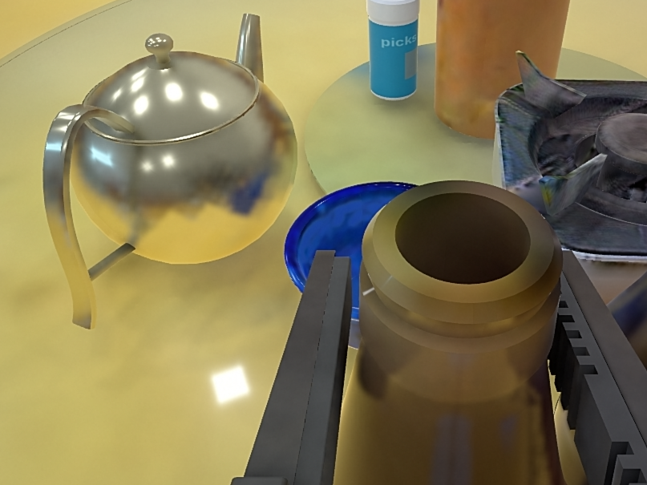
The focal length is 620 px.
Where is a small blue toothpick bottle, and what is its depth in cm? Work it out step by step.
Location: (398, 35)
Opposite edges: (368, 41), (417, 41)
Span in the image = 417 - 368 = 49 px
True span ≈ 4.1 cm
Distance = focal length · true span / span in the image = 620 · 4.1 / 49 = 51.9 cm
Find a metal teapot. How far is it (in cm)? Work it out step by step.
Location: (170, 185)
Opposite edges: (44, 205), (293, 128)
Span in the image = √((293 - 44)² + (205 - 128)²) = 261 px
True span ≈ 13.6 cm
Distance = focal length · true span / span in the image = 620 · 13.6 / 261 = 32.3 cm
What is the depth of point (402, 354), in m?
0.08
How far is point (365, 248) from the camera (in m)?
0.08
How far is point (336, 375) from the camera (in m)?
0.09
